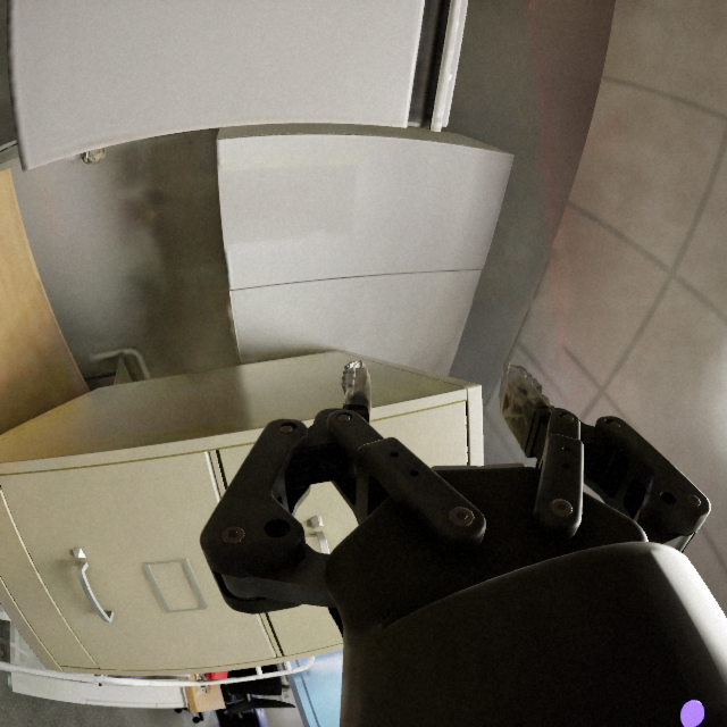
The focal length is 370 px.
1. Estimate, in the real 3D scene, the distance from the spot at pixel [382, 48] to the spot at pixel [16, 471].
Options: 14.0 cm | 55.3 cm | 35.0 cm | 22.2 cm
55.3 cm
2. Would you say the spot at pixel [357, 552] or the spot at pixel [536, 726] is farther from the camera?
Options: the spot at pixel [536, 726] | the spot at pixel [357, 552]
the spot at pixel [357, 552]
3. Which of the spot at pixel [189, 19] and the spot at pixel [138, 658] is at the greater distance from the camera?
Options: the spot at pixel [189, 19] | the spot at pixel [138, 658]
the spot at pixel [138, 658]
4. Which lies at a shorter distance from the camera: the spot at pixel [382, 48] or the spot at pixel [16, 471]?
Options: the spot at pixel [16, 471] | the spot at pixel [382, 48]
the spot at pixel [382, 48]
